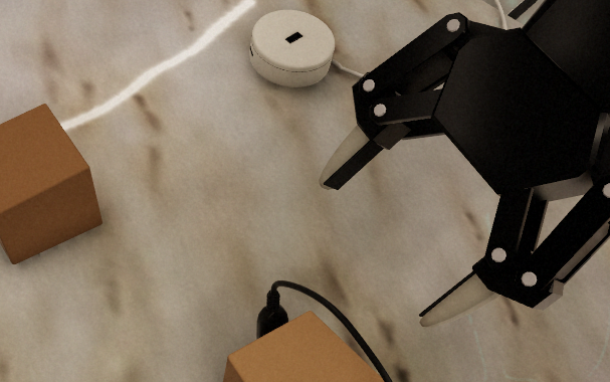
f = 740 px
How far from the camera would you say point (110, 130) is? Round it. 48 cm
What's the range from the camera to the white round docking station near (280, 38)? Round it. 53 cm
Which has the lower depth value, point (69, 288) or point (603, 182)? point (603, 182)
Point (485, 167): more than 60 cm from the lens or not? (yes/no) no
